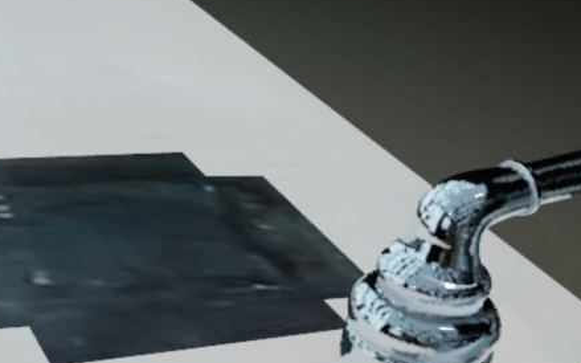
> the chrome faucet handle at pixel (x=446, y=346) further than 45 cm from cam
No
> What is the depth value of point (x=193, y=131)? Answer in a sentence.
In camera coordinates, point (x=193, y=131) has a depth of 51.3 cm.
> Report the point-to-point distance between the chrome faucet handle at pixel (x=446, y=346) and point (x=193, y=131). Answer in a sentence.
Taking depth into account, the chrome faucet handle at pixel (x=446, y=346) and point (x=193, y=131) are 26.9 cm apart.
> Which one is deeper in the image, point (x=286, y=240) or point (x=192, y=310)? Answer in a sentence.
Seen from the camera, of point (x=192, y=310) and point (x=286, y=240) the further one is point (x=286, y=240).
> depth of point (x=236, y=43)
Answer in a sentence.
Judging by eye, point (x=236, y=43) is 65.8 cm from the camera.
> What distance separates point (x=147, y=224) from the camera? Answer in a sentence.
Point (x=147, y=224) appears at a camera distance of 41.6 cm.
